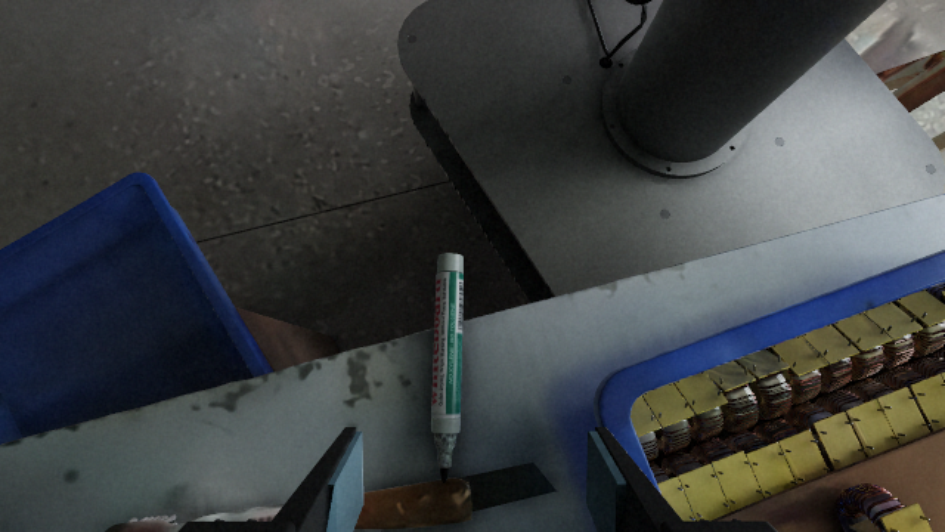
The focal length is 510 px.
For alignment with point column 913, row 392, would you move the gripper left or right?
I'm going with right.
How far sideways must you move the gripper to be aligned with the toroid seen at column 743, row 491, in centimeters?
Should be 13.3 cm right.
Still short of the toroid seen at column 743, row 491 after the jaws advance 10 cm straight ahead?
no
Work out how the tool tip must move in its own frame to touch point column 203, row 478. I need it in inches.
Shift 6.0 in left, 2.1 in down and 3.6 in forward.
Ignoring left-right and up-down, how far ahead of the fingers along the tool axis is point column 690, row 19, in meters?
Around 0.293 m to go.
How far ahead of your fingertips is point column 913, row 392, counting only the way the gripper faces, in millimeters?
About 76 mm along the axis.
